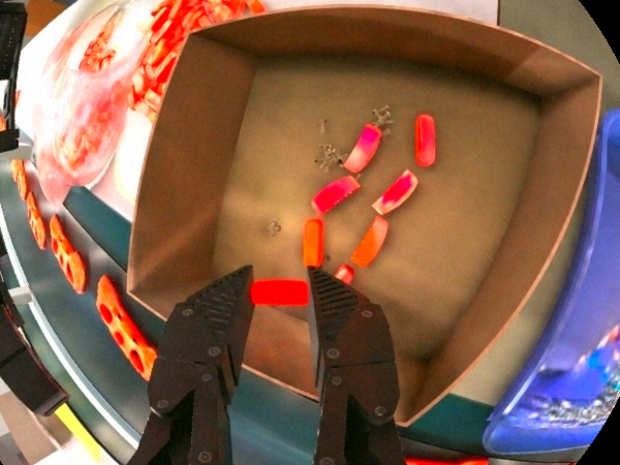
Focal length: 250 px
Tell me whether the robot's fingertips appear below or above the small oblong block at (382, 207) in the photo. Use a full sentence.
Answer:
The robot's fingertips appear below the small oblong block at (382, 207) in the photo.
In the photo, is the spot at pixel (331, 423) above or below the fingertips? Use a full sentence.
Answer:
The spot at pixel (331, 423) appears below the fingertips in the photo.
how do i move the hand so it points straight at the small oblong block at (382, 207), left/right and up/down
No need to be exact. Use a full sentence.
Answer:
To aim the arm at the small oblong block at (382, 207), jog it 6 cm to the right and 4 cm up.
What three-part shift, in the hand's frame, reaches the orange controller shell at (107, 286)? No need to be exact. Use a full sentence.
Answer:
The displacement from the fingertips to the orange controller shell at (107, 286) in the end-effector frame is 21 cm to the left, 6 cm down and 9 cm forward.
